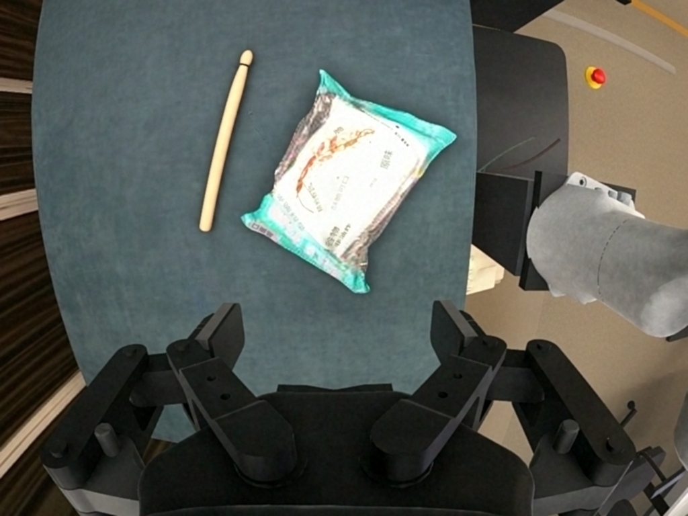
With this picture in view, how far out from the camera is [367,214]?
0.377 metres

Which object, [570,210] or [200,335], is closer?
[200,335]

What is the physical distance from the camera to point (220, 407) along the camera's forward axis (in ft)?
0.217

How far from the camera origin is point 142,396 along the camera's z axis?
93 mm

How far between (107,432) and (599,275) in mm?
396

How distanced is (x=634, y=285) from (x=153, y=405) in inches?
14.20

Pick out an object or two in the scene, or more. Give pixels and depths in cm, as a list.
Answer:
- wooden drumstick (240, 82): 36.0 cm

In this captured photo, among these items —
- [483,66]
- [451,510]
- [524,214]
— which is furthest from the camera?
[483,66]

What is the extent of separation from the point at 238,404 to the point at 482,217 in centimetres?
58.6

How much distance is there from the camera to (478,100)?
0.891 meters

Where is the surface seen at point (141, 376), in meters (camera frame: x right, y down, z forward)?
(-0.066, 0.038, 0.091)

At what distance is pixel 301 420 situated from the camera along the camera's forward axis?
7.2 centimetres

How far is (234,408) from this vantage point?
0.217 feet

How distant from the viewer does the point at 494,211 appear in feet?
1.724

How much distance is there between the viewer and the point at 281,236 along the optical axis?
0.409 metres

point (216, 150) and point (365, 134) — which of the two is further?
point (216, 150)

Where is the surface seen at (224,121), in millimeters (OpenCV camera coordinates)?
(-147, -168, 373)

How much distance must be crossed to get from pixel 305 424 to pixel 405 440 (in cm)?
2.6
